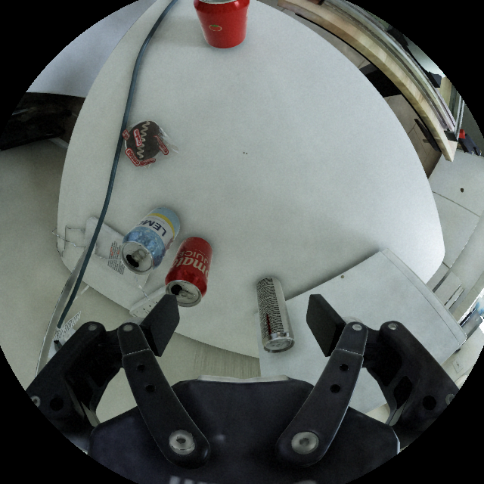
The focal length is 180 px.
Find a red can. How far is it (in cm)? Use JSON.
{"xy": [197, 262], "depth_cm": 26.5}
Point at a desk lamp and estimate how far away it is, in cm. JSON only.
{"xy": [74, 274], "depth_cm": 22.6}
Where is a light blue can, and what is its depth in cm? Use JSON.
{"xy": [155, 238], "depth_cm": 22.0}
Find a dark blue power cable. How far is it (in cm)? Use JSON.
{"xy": [122, 127], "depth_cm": 20.8}
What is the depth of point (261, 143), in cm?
25.6
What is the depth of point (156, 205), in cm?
29.9
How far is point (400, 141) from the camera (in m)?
0.23
